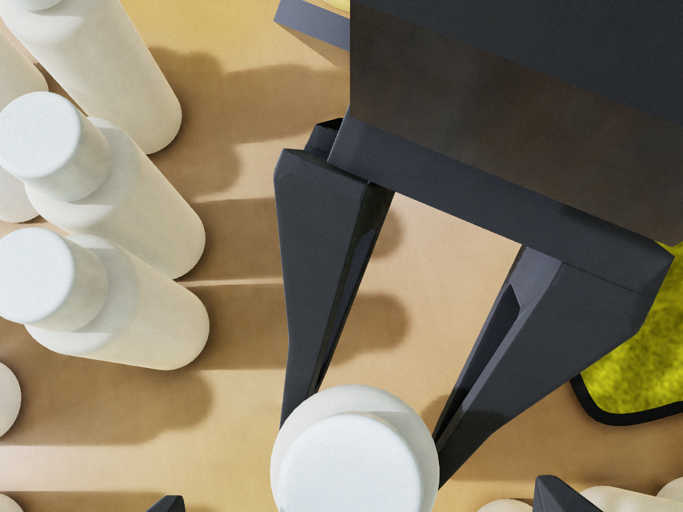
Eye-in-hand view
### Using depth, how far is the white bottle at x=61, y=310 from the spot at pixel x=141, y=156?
~6.5 cm

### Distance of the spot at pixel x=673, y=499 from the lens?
Approximately 26.7 cm.

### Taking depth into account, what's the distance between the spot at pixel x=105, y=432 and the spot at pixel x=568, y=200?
Looks like 26.8 cm.

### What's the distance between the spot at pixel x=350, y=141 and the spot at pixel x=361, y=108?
roughly 5.4 cm

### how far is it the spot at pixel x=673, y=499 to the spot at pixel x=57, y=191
That's roughly 25.4 cm.

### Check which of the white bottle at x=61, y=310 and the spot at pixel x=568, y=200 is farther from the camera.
My answer is the white bottle at x=61, y=310.

